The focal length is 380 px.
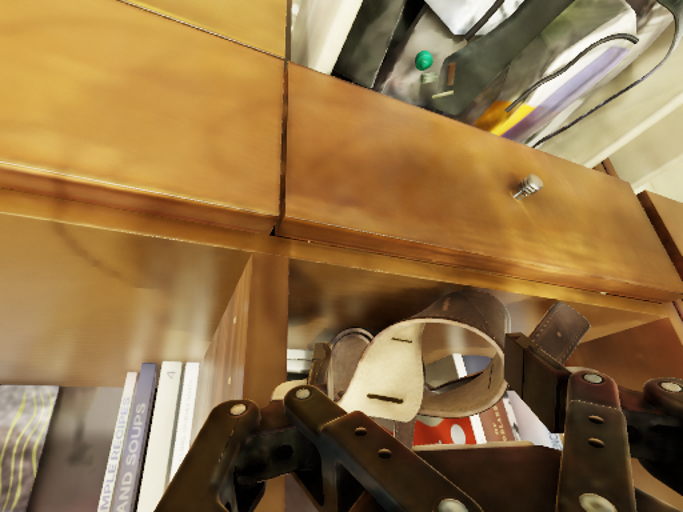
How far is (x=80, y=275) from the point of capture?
7.87 inches

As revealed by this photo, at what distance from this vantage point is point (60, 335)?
0.281m

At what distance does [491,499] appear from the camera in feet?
0.250

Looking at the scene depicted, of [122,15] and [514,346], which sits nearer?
[514,346]

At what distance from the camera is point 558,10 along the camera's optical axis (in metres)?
0.292

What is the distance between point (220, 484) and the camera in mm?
82

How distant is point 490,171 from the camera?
0.278 meters

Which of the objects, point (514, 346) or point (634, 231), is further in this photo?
point (634, 231)

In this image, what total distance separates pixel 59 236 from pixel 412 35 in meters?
0.316

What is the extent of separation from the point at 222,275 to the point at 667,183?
30.54 inches

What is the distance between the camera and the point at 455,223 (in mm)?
234

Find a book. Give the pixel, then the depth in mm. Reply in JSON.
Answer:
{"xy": [159, 446], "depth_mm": 325}

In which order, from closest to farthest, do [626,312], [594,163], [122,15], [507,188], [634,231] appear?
[122,15] → [507,188] → [626,312] → [634,231] → [594,163]

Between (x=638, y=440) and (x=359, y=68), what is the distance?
0.998 feet

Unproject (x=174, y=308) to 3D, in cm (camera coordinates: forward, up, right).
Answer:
(24.7, -3.5, -11.0)

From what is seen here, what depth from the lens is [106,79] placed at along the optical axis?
0.591 feet

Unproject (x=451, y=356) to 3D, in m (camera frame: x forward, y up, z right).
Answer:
(0.397, -0.106, 0.116)

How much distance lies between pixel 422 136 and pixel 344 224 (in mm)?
109
